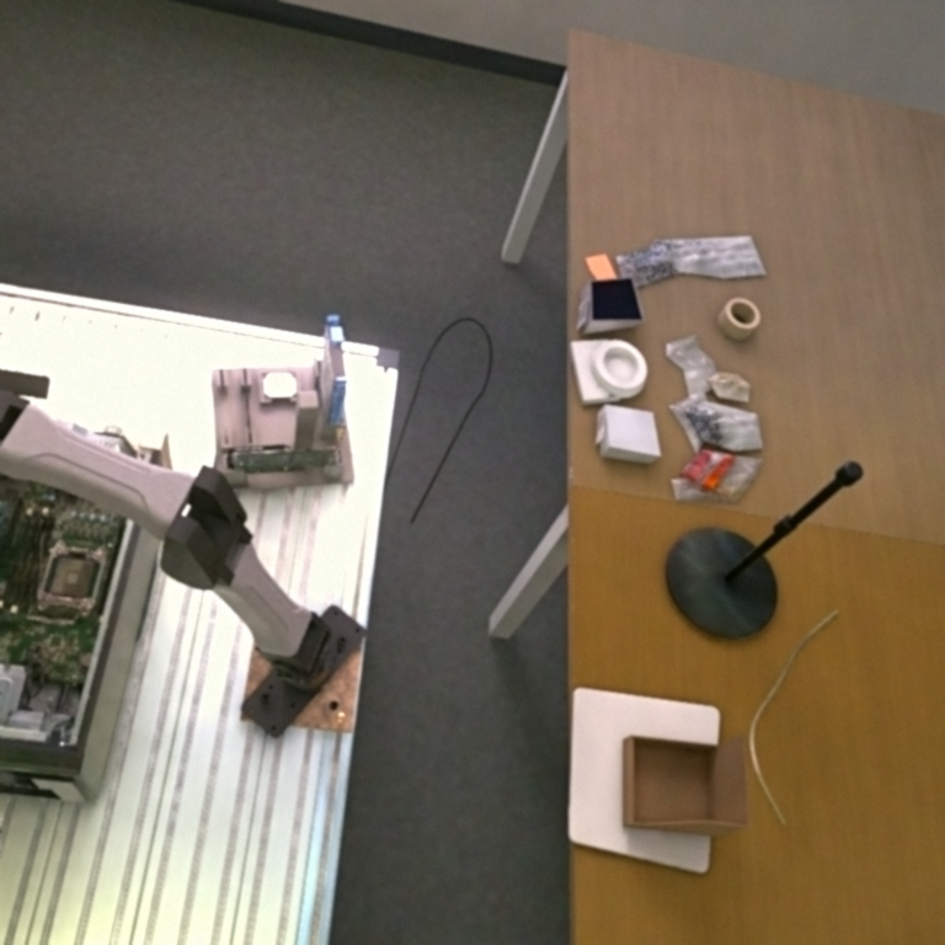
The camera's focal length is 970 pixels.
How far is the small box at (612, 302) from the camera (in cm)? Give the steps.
True size ≈ 11.9 cm
Edges: (579, 307), (639, 299)
Size in pixels = sqrt((639 - 579)^2 + (307 - 299)^2) = 61 px
Depth = focal length * true size / size in pixels = 970 * 11.9 / 61 = 189.2 cm
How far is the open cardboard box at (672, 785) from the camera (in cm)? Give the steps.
True size ≈ 18.3 cm
Edges: (622, 786), (747, 784)
Size in pixels = sqrt((747 - 622)^2 + (786 - 784)^2) = 125 px
Depth = focal length * true size / size in pixels = 970 * 18.3 / 125 = 142.0 cm
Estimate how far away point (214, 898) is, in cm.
123.3
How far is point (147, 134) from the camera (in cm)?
283.1
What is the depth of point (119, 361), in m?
1.549
